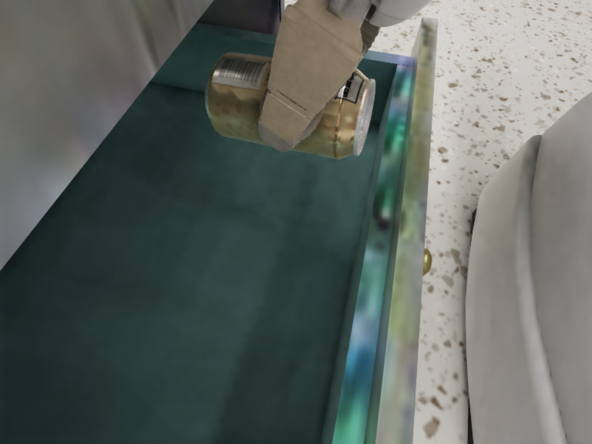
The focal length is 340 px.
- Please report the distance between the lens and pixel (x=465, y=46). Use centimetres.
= 75.6
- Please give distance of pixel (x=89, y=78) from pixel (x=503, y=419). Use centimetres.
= 39.2
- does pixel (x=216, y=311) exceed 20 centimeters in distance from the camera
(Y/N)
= Y.
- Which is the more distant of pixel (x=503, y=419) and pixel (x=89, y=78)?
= pixel (x=503, y=419)
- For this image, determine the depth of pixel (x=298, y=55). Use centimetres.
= 18.9
